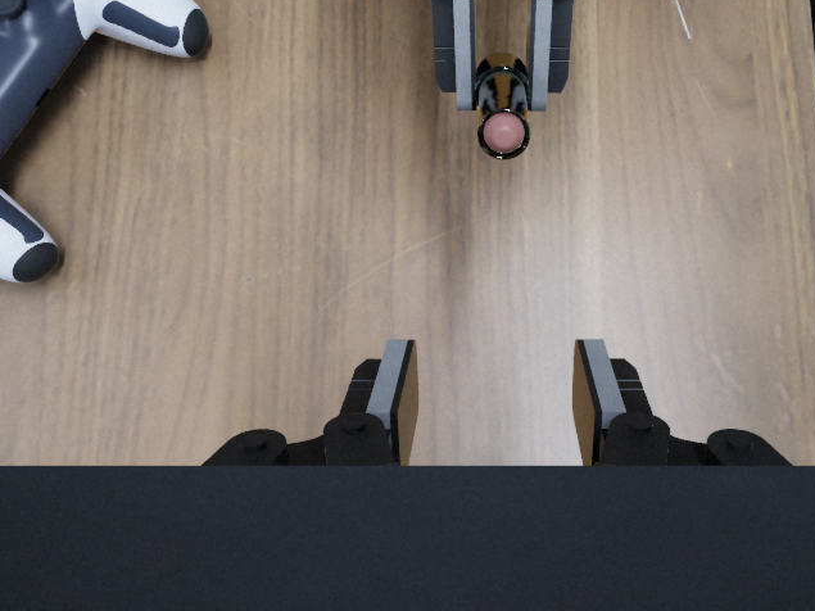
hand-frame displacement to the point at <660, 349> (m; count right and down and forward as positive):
[+0.08, +0.07, +0.15]
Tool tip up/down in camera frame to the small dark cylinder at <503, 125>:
up
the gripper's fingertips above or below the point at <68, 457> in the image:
above
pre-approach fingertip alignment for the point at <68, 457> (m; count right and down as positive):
[-0.19, +0.11]
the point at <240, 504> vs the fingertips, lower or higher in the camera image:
lower
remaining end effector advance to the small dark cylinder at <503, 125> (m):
0.05
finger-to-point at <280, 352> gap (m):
0.19
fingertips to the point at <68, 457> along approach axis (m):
0.12
